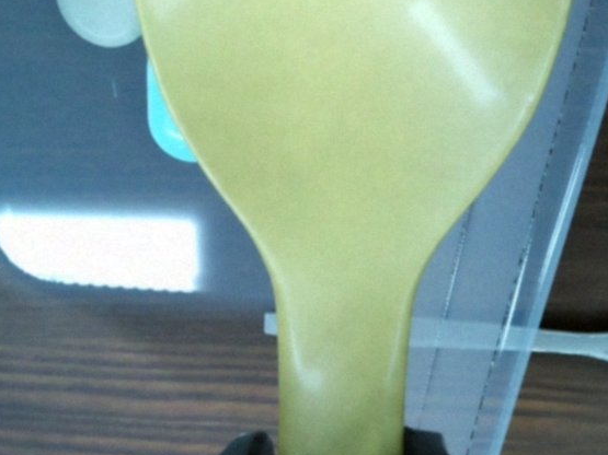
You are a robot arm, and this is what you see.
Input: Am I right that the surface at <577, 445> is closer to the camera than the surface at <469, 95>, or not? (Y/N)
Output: N.
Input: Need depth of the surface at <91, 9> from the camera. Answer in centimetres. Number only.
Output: 19.0
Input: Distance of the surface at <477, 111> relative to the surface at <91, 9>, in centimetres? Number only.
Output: 14.5
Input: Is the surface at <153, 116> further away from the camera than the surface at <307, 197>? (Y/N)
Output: Y.
